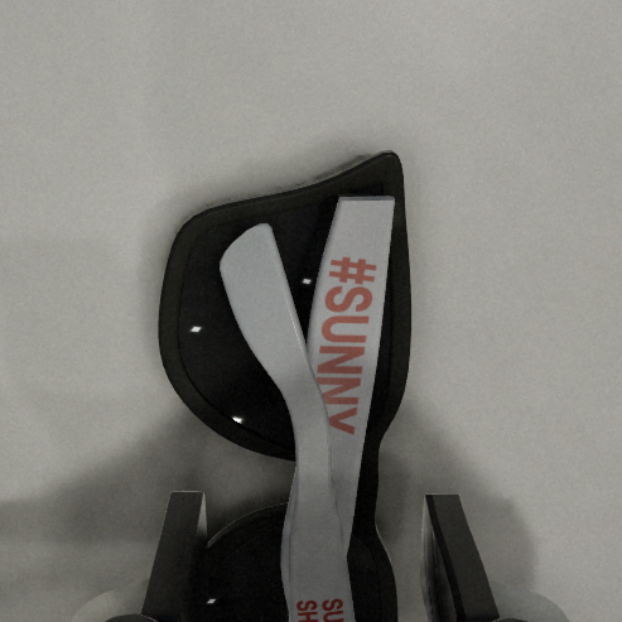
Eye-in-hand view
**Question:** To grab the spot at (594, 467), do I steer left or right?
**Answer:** The spot at (594, 467)? right.

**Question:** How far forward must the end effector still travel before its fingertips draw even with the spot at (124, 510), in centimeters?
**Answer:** It's 0.8 centimeters.

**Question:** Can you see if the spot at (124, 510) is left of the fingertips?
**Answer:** yes

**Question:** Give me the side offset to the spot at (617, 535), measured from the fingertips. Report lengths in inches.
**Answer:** 2.6 inches right, approximately.

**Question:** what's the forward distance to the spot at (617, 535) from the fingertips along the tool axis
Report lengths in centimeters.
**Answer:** Something like 1.0 centimeters.

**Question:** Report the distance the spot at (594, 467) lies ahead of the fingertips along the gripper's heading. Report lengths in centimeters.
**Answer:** Around 0.9 centimeters forward.

